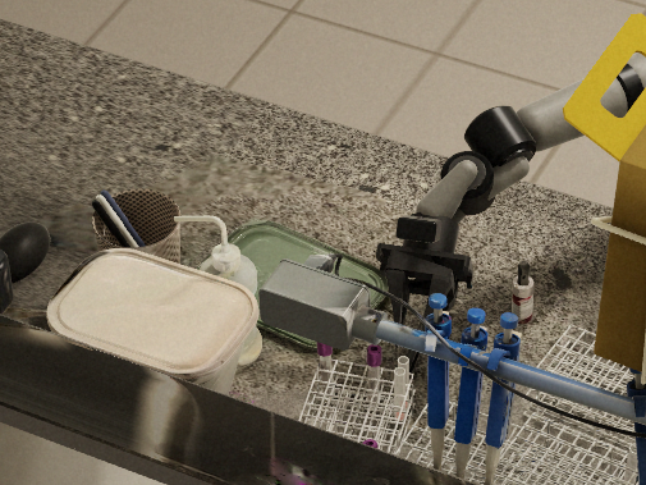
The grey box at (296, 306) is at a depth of 2.31 m.
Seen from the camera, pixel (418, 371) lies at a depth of 2.67 m.
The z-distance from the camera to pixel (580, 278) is 2.77 m.
